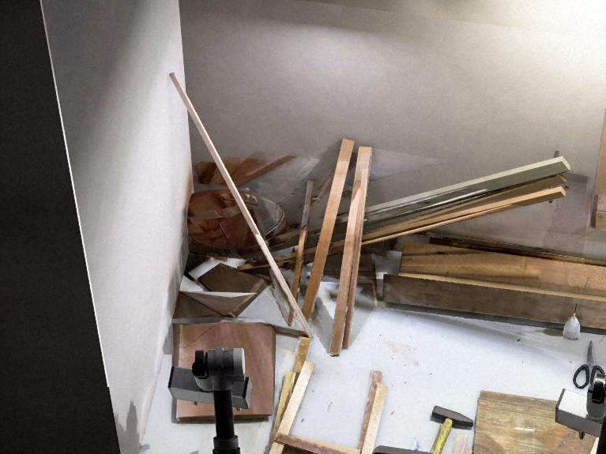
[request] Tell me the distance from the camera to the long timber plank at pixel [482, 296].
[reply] Around 4.58 metres.
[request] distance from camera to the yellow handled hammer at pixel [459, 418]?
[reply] Around 4.44 metres.
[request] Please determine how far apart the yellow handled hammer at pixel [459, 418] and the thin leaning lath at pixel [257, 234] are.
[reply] Around 0.56 metres.
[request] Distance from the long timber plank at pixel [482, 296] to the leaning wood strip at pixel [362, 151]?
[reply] Around 0.43 metres.
